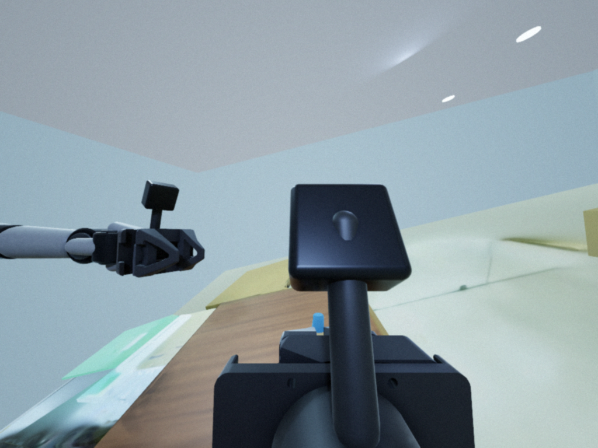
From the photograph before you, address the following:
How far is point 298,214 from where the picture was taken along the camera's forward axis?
0.075m

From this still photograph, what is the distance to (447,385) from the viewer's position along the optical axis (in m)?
0.078

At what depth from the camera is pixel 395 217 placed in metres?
0.075

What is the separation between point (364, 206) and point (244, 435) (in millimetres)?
101

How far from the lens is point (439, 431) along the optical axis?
77mm

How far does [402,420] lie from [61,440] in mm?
590

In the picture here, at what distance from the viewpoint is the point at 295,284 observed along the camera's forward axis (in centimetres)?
7.1

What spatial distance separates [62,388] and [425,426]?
0.809 metres

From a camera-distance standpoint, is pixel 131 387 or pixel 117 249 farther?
pixel 131 387

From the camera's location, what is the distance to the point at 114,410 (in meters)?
0.367

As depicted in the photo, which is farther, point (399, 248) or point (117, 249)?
point (117, 249)

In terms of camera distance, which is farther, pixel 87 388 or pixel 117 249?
pixel 87 388

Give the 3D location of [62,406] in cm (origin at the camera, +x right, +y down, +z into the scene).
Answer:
(-49.9, 38.4, 41.3)

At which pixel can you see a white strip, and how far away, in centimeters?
[125, 367], 45.3 centimeters

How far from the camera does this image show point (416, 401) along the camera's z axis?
0.078 metres

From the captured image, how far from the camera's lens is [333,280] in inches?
2.58

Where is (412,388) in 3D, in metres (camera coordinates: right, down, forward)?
(0.045, 0.065, 0.078)

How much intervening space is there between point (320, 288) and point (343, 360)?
2.3 centimetres
